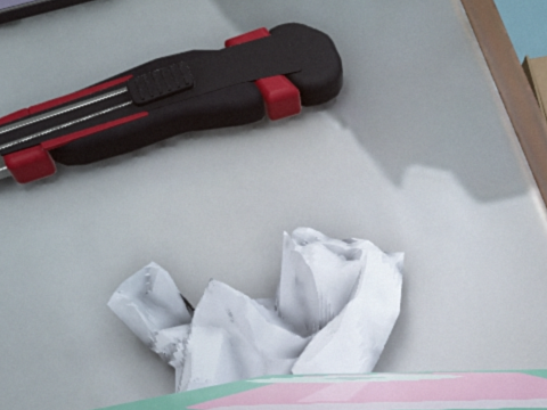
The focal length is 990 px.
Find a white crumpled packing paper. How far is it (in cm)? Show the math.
Position in the image: (329, 334)
Edge pixels: (123, 321), (401, 292)
Apparent size = sqrt((401 - 123)^2 + (321 - 292)^2) = 280 px
Actual size: about 10.7 cm
Depth = focal length * actual size / apparent size = 990 * 10.7 / 280 = 37.8 cm
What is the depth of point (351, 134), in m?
0.441
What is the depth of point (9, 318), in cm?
40.3
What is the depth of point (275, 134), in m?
0.440
